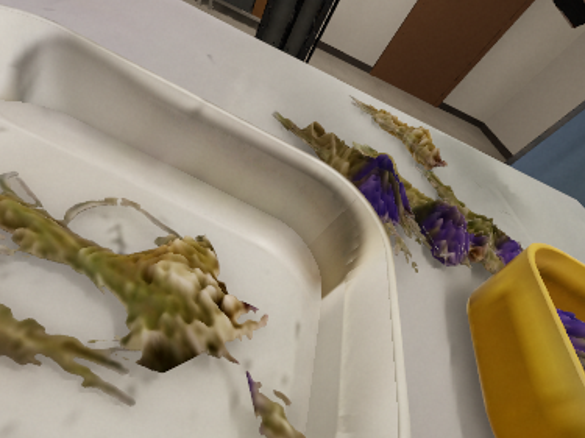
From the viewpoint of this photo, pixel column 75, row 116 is 0.161 metres away.
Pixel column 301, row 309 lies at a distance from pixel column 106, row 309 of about 0.097 metres.
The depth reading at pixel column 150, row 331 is 0.103 metres.
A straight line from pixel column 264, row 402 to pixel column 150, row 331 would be 0.051 metres long.
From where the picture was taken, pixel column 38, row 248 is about 0.110 metres away.
